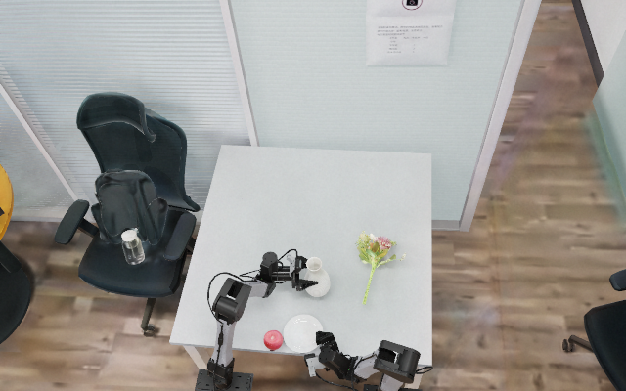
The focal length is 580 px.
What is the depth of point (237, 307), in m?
1.940
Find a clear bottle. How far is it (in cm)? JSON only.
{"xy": [133, 257], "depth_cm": 283.4}
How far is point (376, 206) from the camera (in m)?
2.588
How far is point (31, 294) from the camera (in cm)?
328.7
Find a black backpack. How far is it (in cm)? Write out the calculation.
Location: (111, 192)
Edge pixels: (91, 206), (168, 208)
Apparent size = √((168 - 91)² + (208 - 206)²) = 77 px
Actual size ≈ 37.8 cm
Distance from the camera = focal length × actual size / apparent size = 580 × 37.8 / 77 = 284.7 cm
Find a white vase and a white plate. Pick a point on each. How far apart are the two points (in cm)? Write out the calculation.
White vase: pixel (323, 285), depth ≈ 225.2 cm
White plate: pixel (305, 338), depth ≈ 225.4 cm
Gap in the image plane ≈ 21.5 cm
Depth gap = 225.4 - 225.2 = 0.2 cm
Distance = √(gap in the image plane² + depth gap²) = √(21.5² + 0.2²) = 21.5 cm
